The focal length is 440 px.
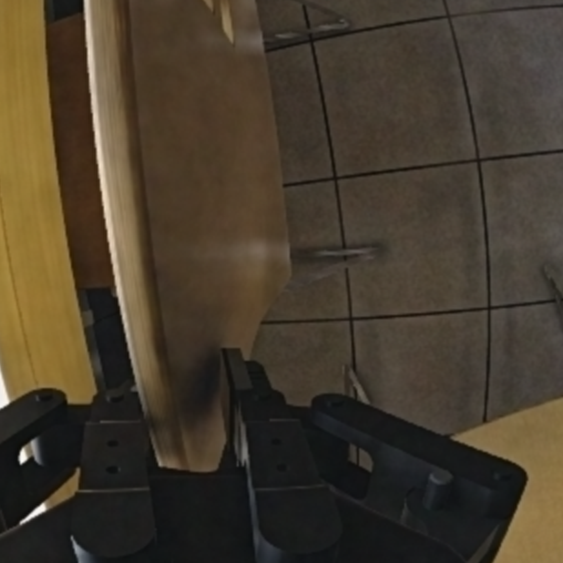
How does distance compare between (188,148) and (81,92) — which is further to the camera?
(81,92)

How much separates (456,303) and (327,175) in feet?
1.25

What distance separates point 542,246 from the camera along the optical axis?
790mm

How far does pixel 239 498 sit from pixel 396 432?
41 millimetres

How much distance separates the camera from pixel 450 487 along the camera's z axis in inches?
3.06

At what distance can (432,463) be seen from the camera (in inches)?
3.27

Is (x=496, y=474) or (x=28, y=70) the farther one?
(x=28, y=70)

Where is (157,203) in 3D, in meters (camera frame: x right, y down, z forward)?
(-0.025, -0.016, 0.084)

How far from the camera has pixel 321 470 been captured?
0.359 feet

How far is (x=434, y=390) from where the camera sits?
92.0 cm

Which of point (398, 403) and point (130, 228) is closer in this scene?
point (130, 228)

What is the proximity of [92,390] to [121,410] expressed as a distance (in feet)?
0.89

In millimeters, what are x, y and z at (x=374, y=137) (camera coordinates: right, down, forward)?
(194, -285, 838)

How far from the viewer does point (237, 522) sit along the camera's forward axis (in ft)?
0.22

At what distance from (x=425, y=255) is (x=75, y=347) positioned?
0.72 meters

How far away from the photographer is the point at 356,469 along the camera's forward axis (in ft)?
0.37

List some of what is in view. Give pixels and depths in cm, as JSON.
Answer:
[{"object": "brown wooden chair", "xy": [150, 208], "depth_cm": 8.0}]

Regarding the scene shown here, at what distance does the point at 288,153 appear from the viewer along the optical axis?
895 mm
